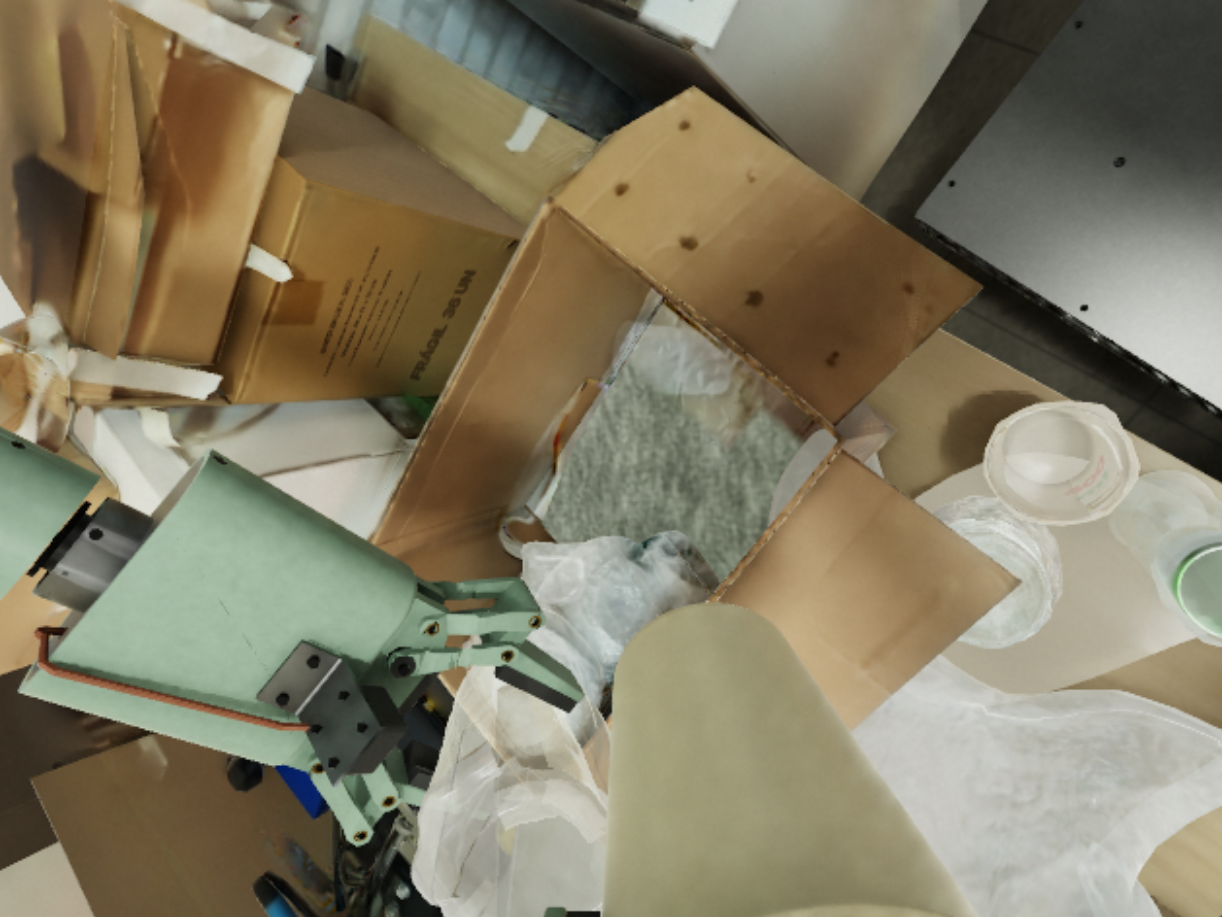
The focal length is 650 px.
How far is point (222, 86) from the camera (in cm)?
43.8
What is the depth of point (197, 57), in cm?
41.7
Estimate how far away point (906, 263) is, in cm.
39.4
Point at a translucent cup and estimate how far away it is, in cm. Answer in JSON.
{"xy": [1044, 482], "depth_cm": 44.7}
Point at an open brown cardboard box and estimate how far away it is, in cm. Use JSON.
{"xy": [857, 302], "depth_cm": 39.5}
